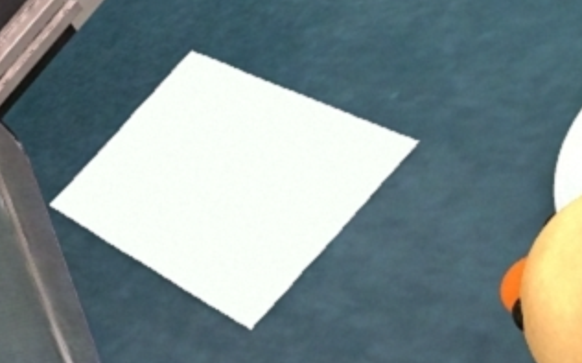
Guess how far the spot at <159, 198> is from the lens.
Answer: 90.4 cm
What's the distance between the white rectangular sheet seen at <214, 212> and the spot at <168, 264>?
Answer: 4.3 cm
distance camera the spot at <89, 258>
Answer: 89.7 cm
